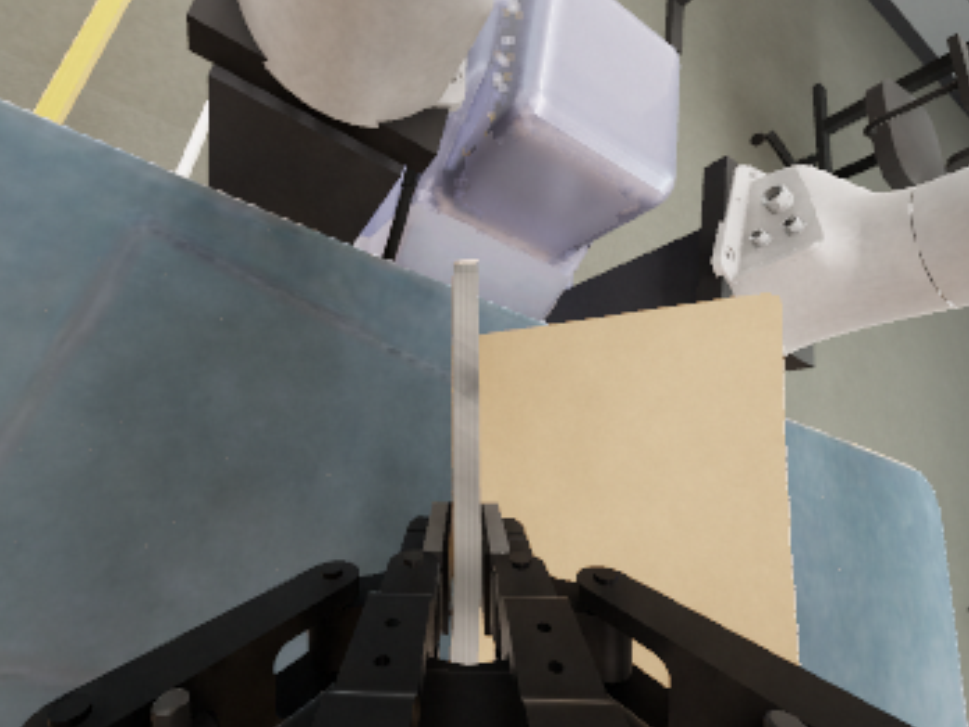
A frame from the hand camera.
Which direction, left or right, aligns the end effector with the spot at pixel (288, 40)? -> left
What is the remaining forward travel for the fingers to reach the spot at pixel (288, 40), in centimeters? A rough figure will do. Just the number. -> 14
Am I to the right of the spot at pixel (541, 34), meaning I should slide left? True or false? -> False.
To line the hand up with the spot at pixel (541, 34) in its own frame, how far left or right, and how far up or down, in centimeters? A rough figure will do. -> right: 7 and up: 33
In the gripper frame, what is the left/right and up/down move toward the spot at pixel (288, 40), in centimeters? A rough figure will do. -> left: 11 and up: 24
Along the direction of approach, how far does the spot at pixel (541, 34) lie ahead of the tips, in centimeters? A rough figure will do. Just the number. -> 29
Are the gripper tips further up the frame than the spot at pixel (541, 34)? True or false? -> False.
